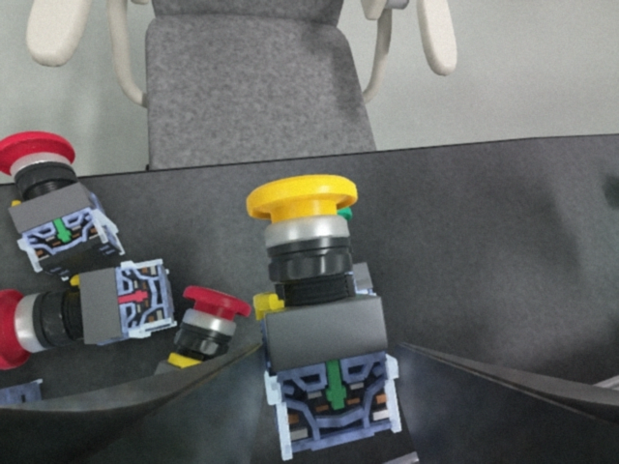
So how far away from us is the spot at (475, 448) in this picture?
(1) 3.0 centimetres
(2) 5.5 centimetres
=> 2
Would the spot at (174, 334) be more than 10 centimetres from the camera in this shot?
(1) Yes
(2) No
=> 1
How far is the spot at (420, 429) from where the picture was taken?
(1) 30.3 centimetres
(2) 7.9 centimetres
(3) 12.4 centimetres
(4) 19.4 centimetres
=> 2
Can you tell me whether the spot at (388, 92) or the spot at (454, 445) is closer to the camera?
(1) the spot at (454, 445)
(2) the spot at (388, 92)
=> 1
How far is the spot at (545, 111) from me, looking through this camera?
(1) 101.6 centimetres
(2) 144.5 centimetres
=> 2
